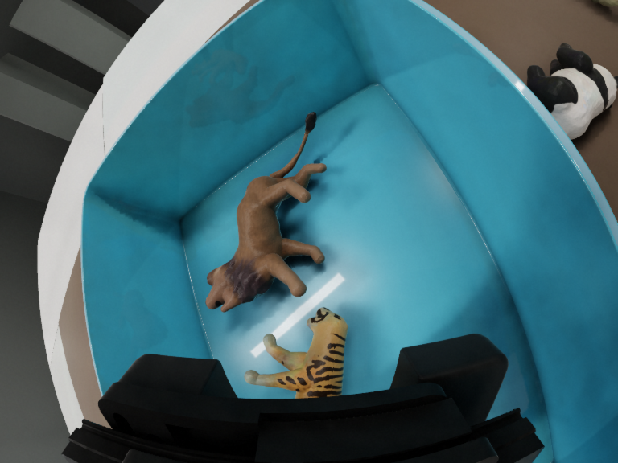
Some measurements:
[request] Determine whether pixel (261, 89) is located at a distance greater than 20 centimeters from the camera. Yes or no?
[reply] No.
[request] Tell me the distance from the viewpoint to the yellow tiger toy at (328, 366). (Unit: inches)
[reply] It's about 4.9 inches away.
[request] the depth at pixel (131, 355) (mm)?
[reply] Its depth is about 145 millimeters.
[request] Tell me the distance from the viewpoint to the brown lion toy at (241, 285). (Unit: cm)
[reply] 15.7 centimeters or so.
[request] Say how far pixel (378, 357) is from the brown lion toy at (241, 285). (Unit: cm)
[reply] Straight line: 9.2 centimeters.
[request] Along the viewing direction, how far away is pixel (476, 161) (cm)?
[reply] It's about 9.8 centimeters away.
